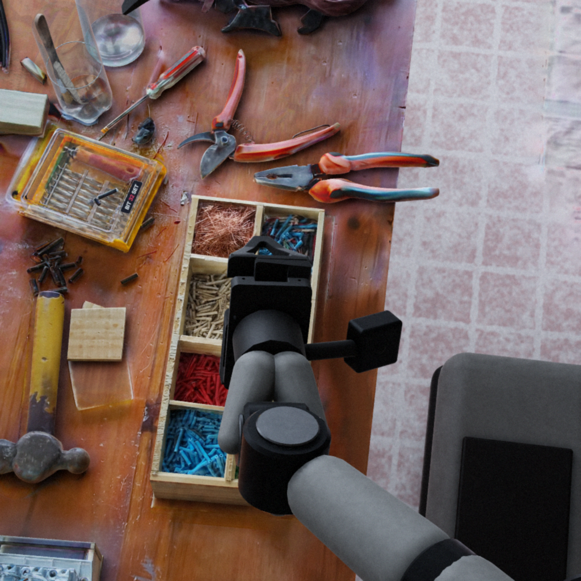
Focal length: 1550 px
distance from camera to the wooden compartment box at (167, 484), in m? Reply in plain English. Along the camera's viewing axis, the wooden compartment box at (167, 484) is 1.46 m out.
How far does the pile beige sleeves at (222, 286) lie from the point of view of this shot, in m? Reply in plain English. From the lens, the pile beige sleeves at (222, 286) is about 1.56 m away.
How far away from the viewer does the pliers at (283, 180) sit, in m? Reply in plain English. The distance between the lens and the pliers at (283, 180) is 1.62 m.
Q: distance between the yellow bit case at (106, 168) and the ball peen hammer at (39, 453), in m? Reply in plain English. The real-world distance between the yellow bit case at (106, 168) and the ball peen hammer at (39, 453) is approximately 0.32 m.
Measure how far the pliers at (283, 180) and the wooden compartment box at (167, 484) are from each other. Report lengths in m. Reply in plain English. A string stretched from the pliers at (283, 180) to the wooden compartment box at (167, 484) would measure 0.35 m.
